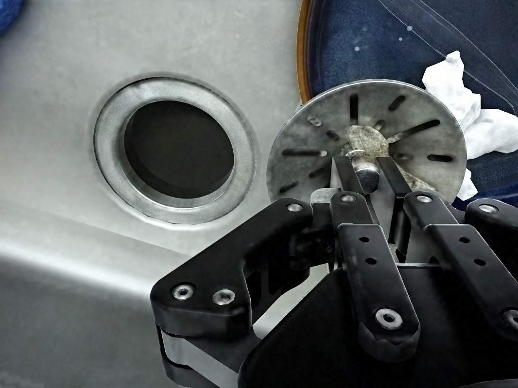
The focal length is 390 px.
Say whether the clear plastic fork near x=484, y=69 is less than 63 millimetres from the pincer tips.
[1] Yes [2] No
[2] No
